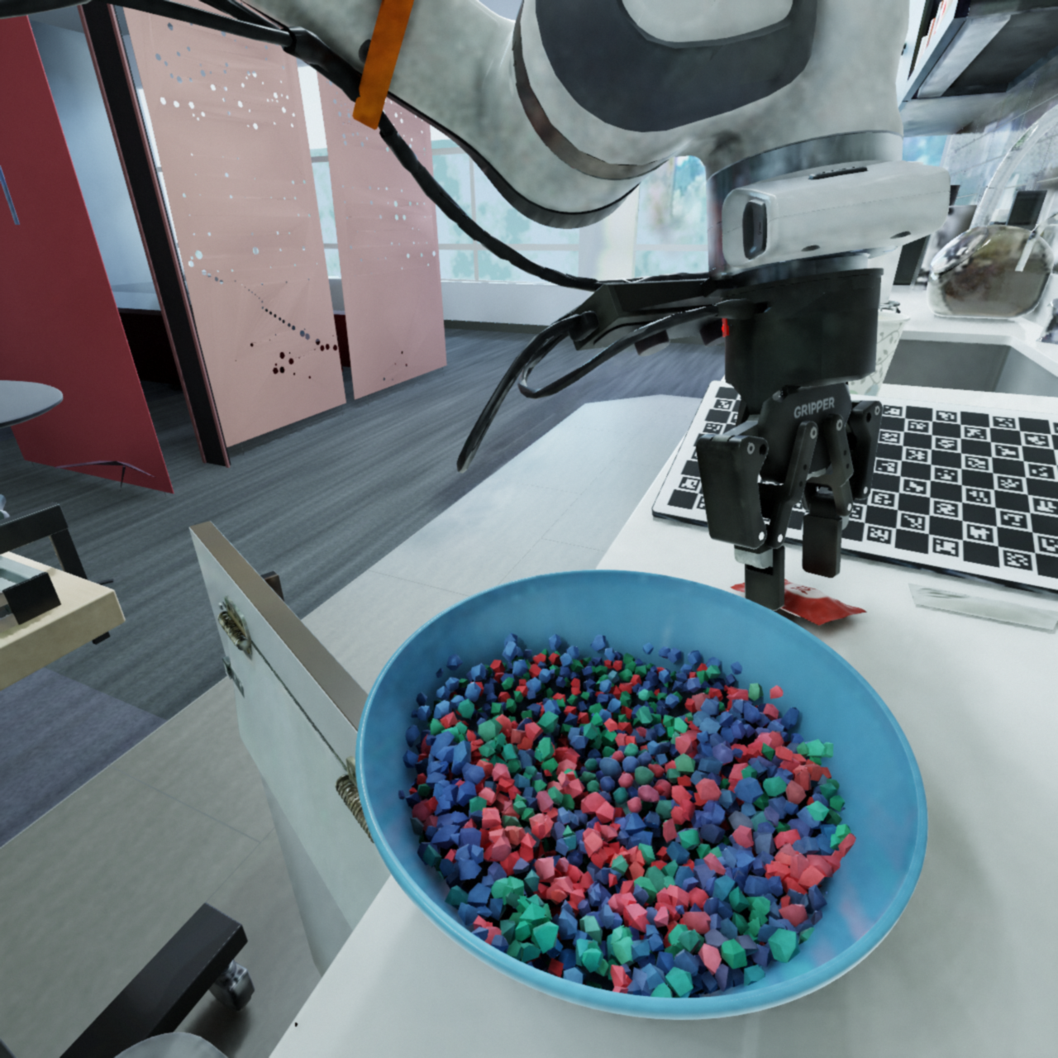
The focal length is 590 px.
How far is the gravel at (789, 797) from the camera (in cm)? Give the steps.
True size: about 3.1 cm
Endpoints: (789, 748), (789, 842)
Apparent size = 842 - 748 = 94 px
Depth = focal length * true size / apparent size = 590 * 3.1 / 94 = 19.5 cm
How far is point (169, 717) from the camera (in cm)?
146.6
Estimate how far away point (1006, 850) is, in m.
0.22
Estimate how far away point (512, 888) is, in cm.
16.7
